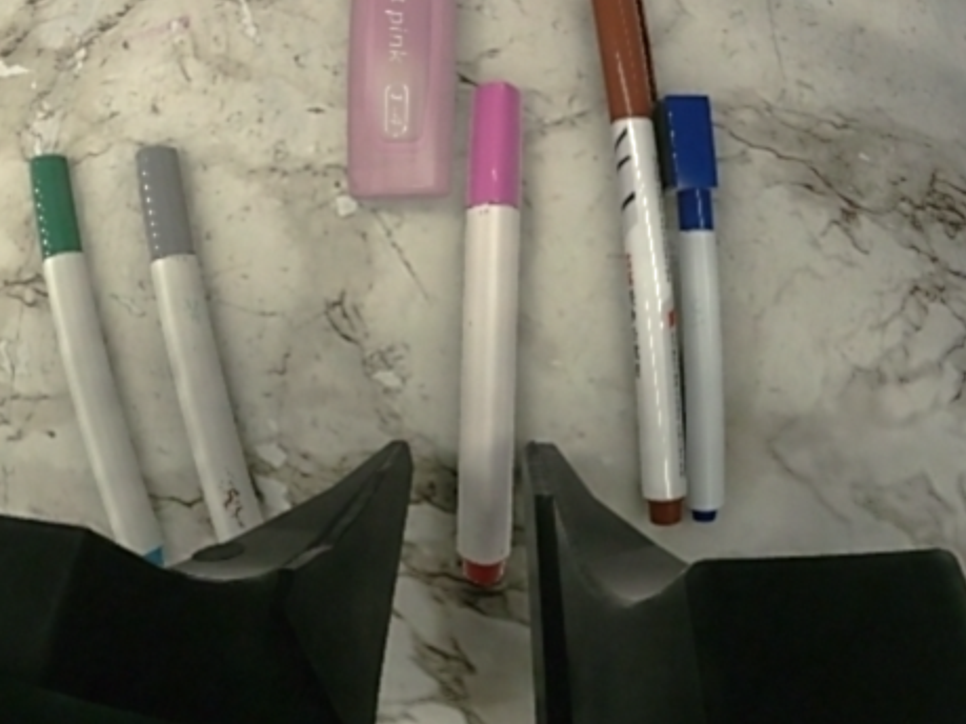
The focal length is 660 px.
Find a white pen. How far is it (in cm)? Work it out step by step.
Pixel: (491, 262)
Edges: (482, 584), (493, 202)
Span in pixels = √((493 − 482)² + (584 − 202)²) = 382 px
Real span ≈ 9.2 cm
Distance from the camera = focal length × real span ÷ span in pixels = 660 × 9.2 ÷ 382 = 15.9 cm
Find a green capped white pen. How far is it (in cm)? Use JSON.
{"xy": [95, 390], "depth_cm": 15.6}
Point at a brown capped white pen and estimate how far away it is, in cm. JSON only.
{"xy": [630, 72], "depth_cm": 14.3}
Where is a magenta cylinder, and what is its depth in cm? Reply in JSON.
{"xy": [483, 179], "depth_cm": 14.7}
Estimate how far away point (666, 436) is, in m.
0.157
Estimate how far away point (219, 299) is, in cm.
16.2
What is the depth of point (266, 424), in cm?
16.7
